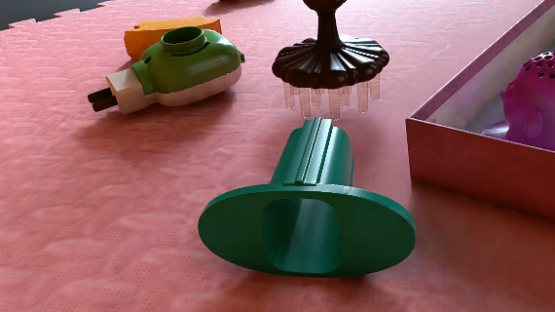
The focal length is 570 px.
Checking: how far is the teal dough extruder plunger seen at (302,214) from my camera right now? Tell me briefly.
Roughly 0.237 m.
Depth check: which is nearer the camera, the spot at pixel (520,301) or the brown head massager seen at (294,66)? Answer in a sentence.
The spot at pixel (520,301) is in front.
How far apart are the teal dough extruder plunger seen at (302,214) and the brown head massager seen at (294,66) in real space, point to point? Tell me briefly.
Around 0.102 m.
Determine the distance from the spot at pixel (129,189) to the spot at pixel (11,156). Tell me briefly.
About 0.092 m, straight-line.
